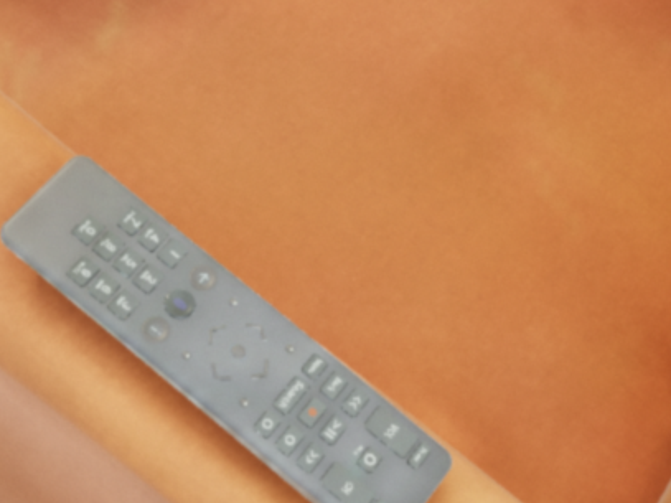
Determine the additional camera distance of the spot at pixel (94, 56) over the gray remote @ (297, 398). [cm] 31.9cm
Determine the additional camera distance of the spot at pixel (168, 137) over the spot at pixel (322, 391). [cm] 29.5cm
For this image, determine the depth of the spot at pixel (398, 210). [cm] 74.9cm
